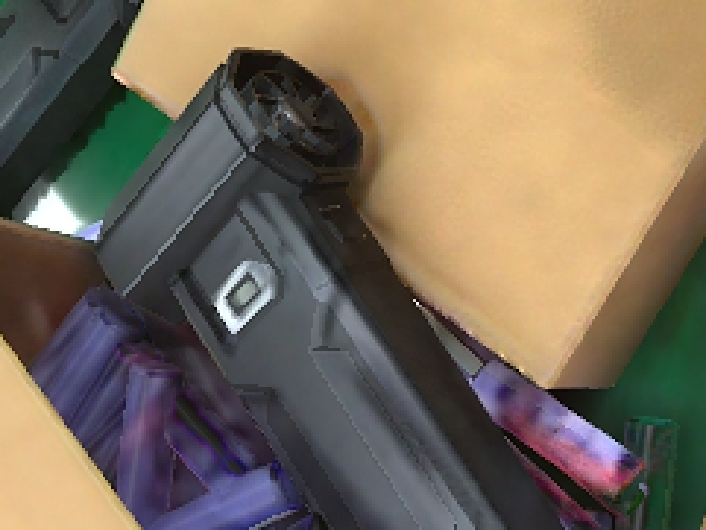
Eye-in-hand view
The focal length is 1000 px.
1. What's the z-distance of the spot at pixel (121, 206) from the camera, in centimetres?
26.3
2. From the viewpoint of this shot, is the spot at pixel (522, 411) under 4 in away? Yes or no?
no
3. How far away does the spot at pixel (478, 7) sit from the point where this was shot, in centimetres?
24.9
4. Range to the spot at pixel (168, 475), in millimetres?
269
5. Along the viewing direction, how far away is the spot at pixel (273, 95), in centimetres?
24.8
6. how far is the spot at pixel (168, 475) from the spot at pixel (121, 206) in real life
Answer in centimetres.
7.1
